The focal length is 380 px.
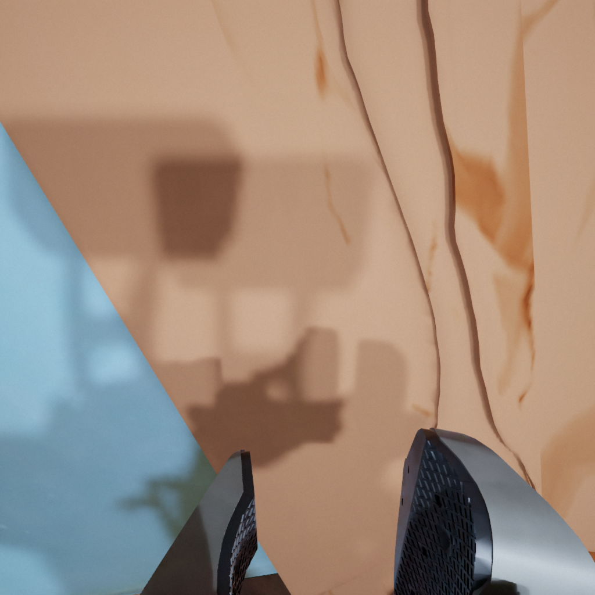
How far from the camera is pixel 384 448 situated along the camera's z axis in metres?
0.189

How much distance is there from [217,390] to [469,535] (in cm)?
12.9

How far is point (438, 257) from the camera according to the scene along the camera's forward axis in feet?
0.469

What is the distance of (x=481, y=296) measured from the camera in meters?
0.149

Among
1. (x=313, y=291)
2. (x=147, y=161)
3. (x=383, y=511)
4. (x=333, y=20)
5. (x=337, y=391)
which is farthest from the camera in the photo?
(x=383, y=511)

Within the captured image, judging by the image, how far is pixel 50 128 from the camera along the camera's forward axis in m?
0.127

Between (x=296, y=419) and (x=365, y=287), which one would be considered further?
(x=296, y=419)

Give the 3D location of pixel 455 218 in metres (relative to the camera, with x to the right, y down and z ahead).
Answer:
(0.056, -0.028, 0.133)

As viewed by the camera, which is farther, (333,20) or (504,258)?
(504,258)

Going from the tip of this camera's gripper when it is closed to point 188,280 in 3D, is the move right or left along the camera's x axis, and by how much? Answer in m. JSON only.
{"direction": "left", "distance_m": 0.052}

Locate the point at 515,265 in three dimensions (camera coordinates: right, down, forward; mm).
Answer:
(83, -12, 143)

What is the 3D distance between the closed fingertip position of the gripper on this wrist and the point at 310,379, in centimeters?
6.3

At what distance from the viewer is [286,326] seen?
0.159 metres

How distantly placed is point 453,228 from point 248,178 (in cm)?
7.4

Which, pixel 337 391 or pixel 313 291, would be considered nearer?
pixel 313 291

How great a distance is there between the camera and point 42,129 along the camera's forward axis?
0.418 ft

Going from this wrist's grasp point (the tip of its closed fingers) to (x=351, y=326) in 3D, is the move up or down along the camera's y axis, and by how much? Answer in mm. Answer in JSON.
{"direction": "up", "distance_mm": 33}

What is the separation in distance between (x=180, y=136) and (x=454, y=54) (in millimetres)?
89

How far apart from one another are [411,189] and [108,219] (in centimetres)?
11.1

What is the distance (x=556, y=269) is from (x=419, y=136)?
74 mm

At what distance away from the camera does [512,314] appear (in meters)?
0.153

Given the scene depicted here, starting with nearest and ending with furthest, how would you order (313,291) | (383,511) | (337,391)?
(313,291) → (337,391) → (383,511)

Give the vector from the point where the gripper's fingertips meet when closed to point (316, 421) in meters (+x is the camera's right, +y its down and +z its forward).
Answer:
(0.001, 0.015, 0.074)

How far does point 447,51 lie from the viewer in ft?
0.369

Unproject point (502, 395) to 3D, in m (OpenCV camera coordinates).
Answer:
(0.093, 0.044, 0.171)

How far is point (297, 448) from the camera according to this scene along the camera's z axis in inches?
7.55

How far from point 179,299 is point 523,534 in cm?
13.2
